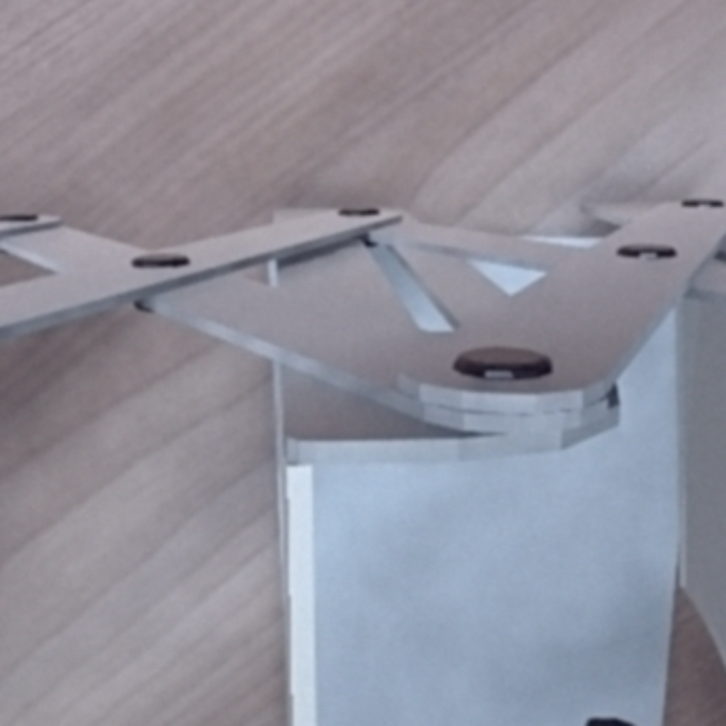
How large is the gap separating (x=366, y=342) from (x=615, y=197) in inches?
5.76

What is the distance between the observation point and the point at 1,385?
0.726ft

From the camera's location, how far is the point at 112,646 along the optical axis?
0.775ft

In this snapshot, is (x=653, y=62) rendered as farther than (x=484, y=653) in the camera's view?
No

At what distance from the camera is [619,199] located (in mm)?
224

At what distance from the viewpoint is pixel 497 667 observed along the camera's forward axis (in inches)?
9.51

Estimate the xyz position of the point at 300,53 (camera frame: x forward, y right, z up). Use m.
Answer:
(0.212, -0.012, 0.059)

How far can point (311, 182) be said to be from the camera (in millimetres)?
218

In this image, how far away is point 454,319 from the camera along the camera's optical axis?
0.107 m

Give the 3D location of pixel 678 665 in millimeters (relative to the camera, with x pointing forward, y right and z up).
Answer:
(248, 69, -66)

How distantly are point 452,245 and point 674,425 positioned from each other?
10.2 centimetres

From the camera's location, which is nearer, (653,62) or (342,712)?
(653,62)

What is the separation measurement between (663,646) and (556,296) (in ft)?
0.534

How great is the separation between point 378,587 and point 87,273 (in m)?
0.134

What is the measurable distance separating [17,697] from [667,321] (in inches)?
6.26

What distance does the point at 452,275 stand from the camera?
13.2 centimetres

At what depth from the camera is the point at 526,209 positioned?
223mm

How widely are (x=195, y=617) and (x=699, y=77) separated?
0.151m

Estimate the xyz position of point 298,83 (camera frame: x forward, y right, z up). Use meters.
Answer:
(0.213, -0.013, 0.054)

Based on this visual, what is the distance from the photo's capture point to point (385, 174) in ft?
0.717
